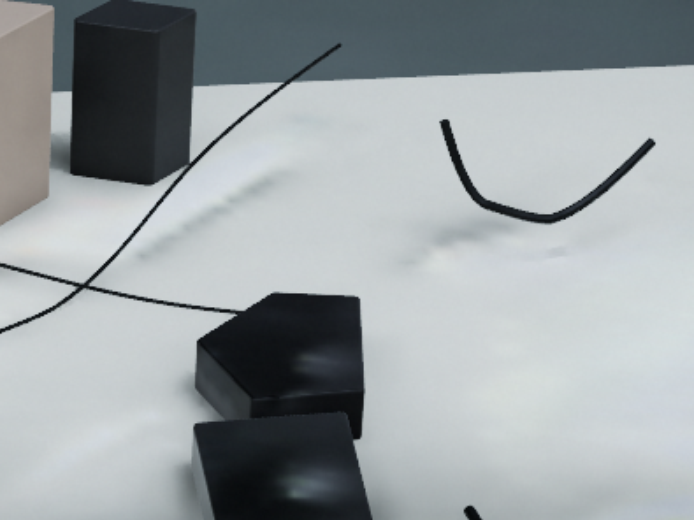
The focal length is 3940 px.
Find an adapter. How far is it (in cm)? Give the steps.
Pixel: (252, 489)
Edge pixels: (200, 505), (363, 483)
Span in pixels = √((363 - 200)² + (505 - 483)²) = 164 px
Real span ≈ 7.1 cm
Distance from the camera = focal length · real span / span in pixels = 3940 · 7.1 / 164 = 170.6 cm
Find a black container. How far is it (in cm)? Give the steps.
Pixel: (120, 137)
Edge pixels: (72, 90), (193, 95)
Span in pixels = √((193 - 72)² + (95 - 90)²) = 121 px
Real span ≈ 6.5 cm
Distance from the camera = focal length · real span / span in pixels = 3940 · 6.5 / 121 = 211.7 cm
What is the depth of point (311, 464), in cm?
171.3
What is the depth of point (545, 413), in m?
1.819
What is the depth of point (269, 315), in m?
1.837
